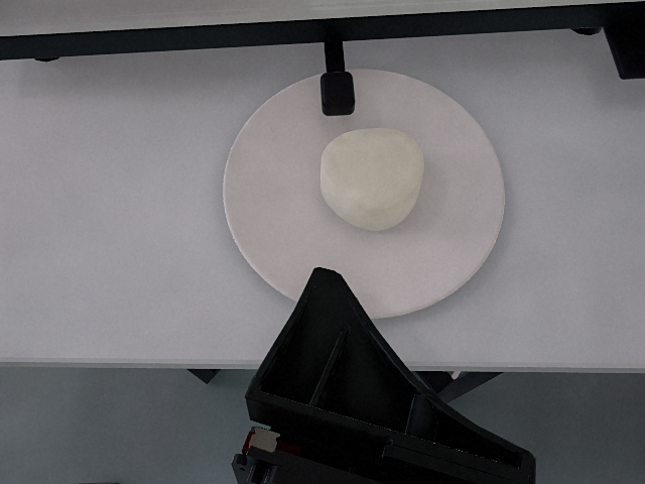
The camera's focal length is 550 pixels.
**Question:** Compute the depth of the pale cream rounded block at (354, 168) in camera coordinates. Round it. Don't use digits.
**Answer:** Twenty-nine centimetres.

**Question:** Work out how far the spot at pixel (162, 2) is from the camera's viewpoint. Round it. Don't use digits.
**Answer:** Thirty centimetres.

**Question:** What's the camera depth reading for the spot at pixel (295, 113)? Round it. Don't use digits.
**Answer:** Thirty-three centimetres.

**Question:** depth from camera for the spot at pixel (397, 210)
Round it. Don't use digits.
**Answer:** Twenty-nine centimetres.

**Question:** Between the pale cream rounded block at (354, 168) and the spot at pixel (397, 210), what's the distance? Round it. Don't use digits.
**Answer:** Three centimetres.

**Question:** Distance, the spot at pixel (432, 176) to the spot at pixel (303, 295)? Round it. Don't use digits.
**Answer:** Twelve centimetres.

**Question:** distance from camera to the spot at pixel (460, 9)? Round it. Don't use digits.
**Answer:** Thirty-one centimetres.

